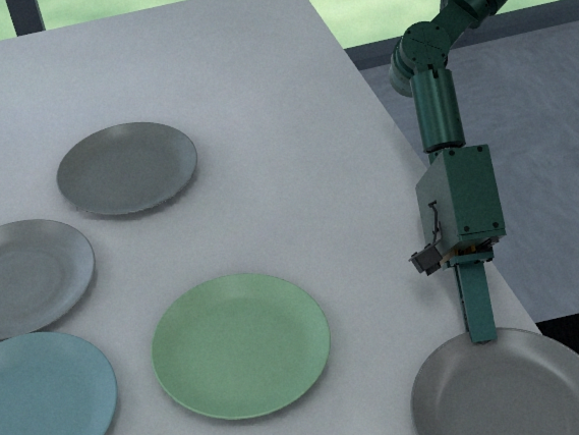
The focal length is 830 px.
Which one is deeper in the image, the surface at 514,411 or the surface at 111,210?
the surface at 111,210
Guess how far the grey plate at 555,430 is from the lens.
759 millimetres
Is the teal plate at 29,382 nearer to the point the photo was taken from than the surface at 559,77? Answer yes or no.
yes
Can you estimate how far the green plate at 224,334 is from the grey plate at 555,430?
331 millimetres
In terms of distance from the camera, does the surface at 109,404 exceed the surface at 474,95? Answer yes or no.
no
